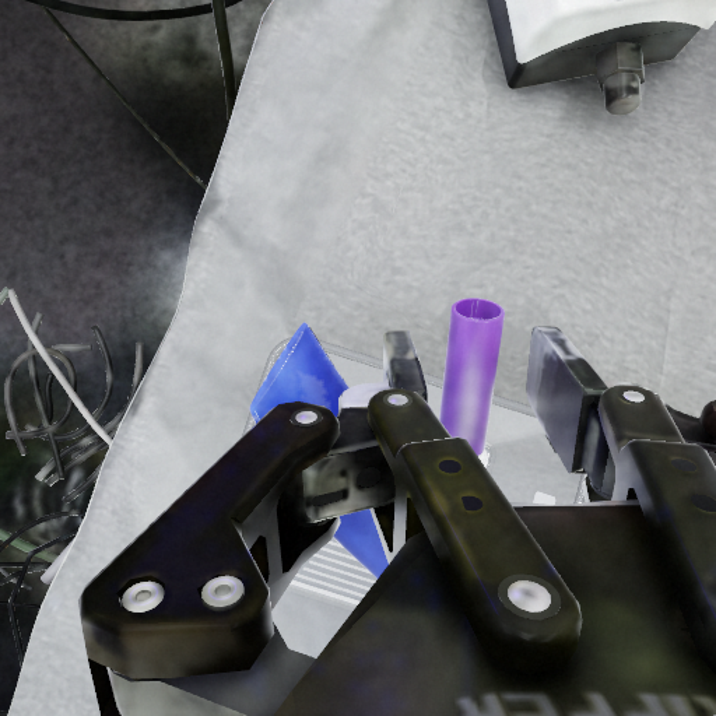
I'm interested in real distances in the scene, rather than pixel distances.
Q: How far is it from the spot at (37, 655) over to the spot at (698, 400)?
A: about 29.0 cm
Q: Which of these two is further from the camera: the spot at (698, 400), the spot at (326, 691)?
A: the spot at (698, 400)
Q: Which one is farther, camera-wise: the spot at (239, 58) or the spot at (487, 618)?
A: the spot at (239, 58)
